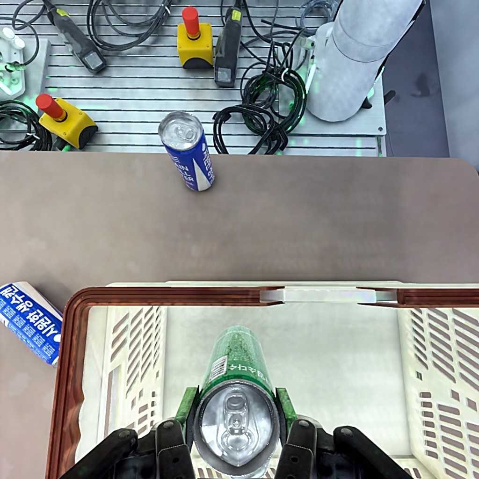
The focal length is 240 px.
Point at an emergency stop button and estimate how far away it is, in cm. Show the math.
Location: (195, 36)
Endpoints: (177, 37), (212, 37)
Size in the image = 212 - 177 = 35 px
Physical size ≈ 8.0 cm
Depth = focal length * physical size / size in the image = 240 * 8.0 / 35 = 54.9 cm
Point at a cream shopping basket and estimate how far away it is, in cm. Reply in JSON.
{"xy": [364, 336], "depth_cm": 35.9}
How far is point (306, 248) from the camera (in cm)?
38.6
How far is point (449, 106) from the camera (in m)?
1.360
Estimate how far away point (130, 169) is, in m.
0.406
